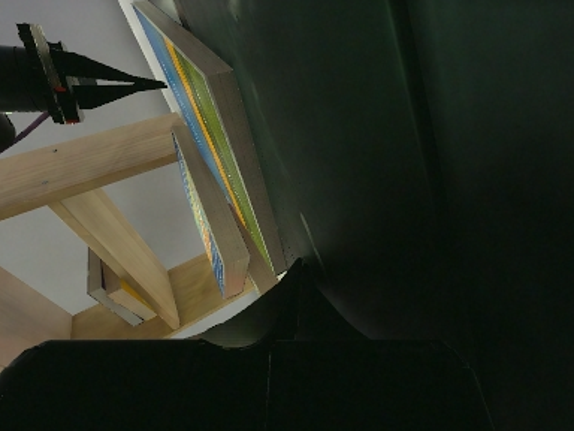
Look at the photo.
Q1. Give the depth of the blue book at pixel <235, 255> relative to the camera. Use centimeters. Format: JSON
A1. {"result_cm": 27.8}

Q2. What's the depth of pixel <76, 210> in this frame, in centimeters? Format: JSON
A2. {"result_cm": 43.5}

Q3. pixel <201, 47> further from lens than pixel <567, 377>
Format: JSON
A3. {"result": true}

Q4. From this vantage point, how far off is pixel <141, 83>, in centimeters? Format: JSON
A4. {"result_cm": 29.3}

